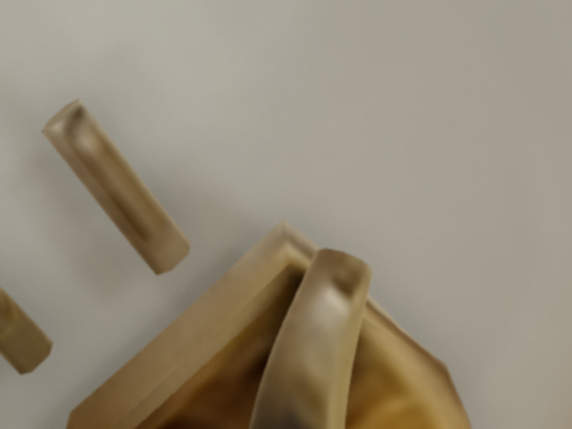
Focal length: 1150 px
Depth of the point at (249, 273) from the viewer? 10.7 cm.
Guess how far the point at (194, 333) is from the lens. 10.7 cm.
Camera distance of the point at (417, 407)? 11.0 cm.
